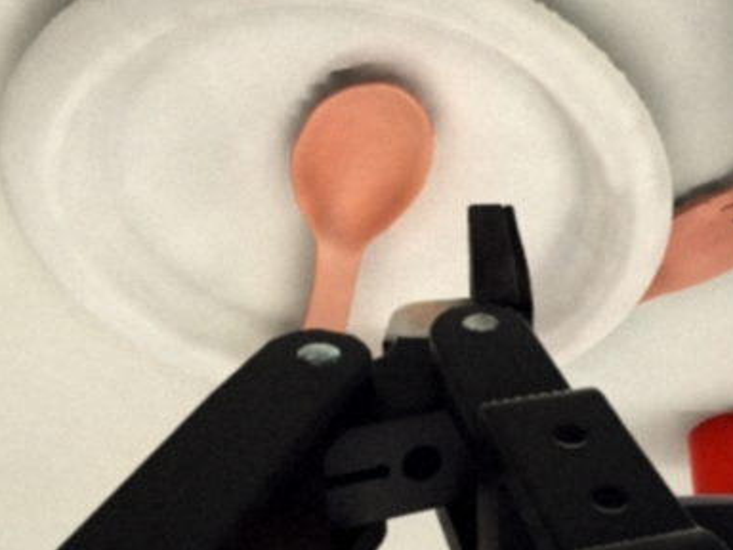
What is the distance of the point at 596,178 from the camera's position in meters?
0.27

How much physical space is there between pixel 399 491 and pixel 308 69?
0.16 meters

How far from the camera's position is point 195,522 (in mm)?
98

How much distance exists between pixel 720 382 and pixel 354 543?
10.32 inches

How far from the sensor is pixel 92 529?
0.319ft

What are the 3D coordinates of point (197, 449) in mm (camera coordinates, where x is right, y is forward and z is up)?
(-16, 108, -17)

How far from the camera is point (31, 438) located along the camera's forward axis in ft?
1.40

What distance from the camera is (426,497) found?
127 mm

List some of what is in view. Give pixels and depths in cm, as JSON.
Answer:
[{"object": "pink utensil", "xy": [373, 182], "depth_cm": 29.0}]

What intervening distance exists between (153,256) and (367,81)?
97 millimetres

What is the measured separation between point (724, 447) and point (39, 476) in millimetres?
267

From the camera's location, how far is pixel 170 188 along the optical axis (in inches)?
12.03

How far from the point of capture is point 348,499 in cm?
12.5

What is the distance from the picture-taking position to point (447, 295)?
33.1cm

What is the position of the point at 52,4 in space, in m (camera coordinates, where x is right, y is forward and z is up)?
(-0.076, 0.262, 0.066)
